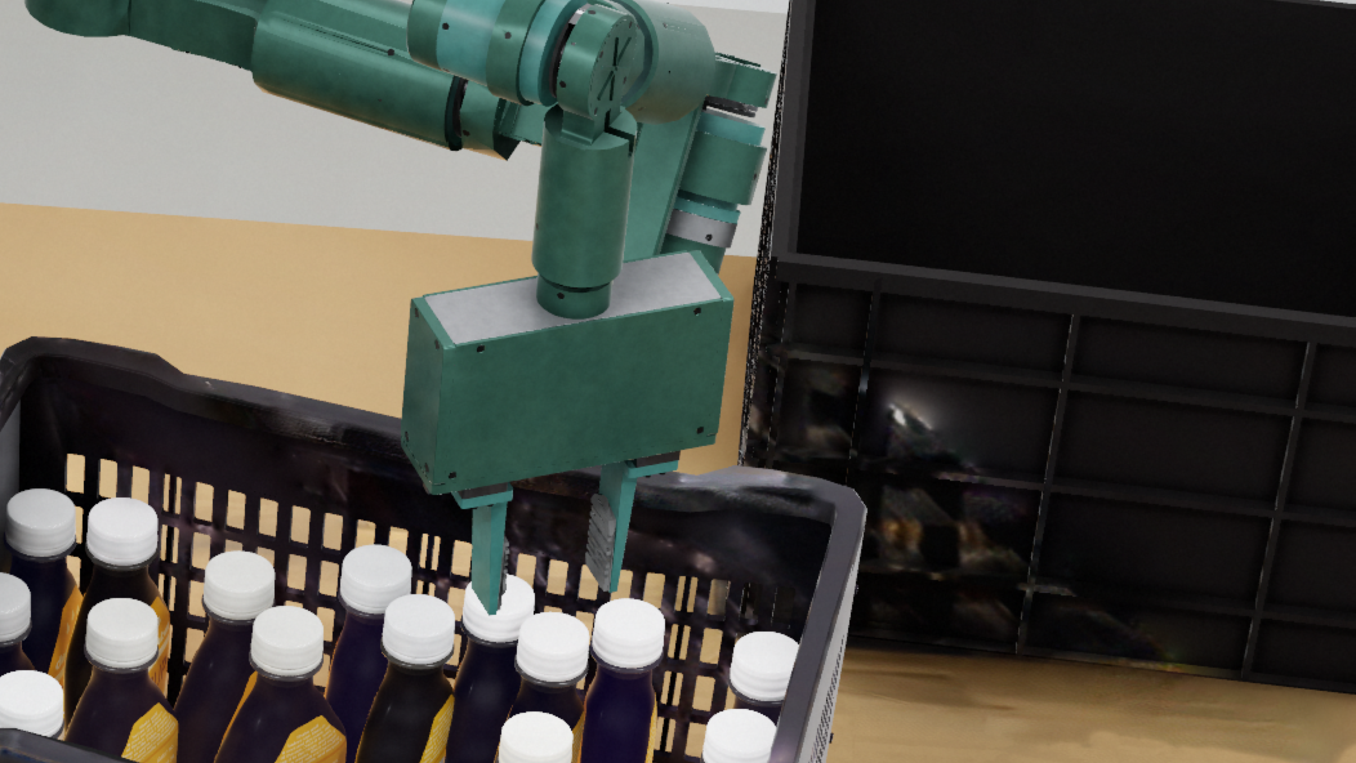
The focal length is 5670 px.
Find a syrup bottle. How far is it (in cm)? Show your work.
Pixel: (637, 627)
Endpoints: (582, 732), (654, 741)
Apparent size = √((654 − 582)² + (741 − 732)²) = 73 px
True size ≈ 3.9 cm
Depth = focal length × true size / apparent size = 5670 × 3.9 / 73 = 302.9 cm
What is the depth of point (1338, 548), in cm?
319.1
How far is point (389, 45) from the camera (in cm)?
290.9
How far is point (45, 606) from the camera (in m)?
3.007
